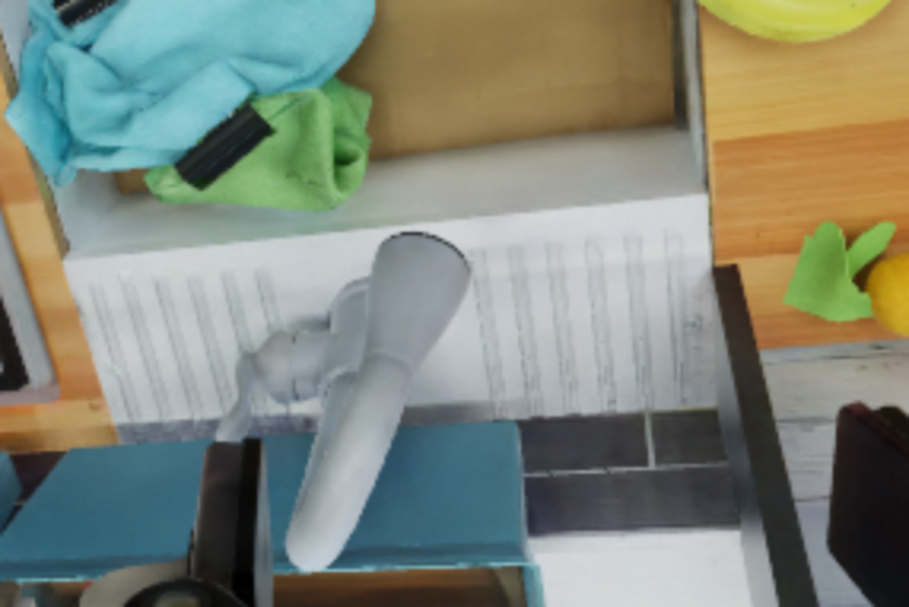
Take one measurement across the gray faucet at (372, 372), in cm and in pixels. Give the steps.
Real size ≈ 12.7 cm
Endpoints: (287, 552), (438, 237)
Apparent size = √((438 − 287)² + (552 − 237)²) = 349 px
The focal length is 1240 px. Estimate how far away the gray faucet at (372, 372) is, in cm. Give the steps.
Distance = focal length × real size / apparent size = 1240 × 12.7 / 349 = 45.1 cm
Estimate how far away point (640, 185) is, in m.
0.59
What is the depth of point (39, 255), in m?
0.65
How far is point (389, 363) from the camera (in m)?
0.43
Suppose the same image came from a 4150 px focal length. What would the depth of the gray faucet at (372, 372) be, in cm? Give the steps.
Distance = focal length × real size / apparent size = 4150 × 12.7 / 349 = 151.0 cm
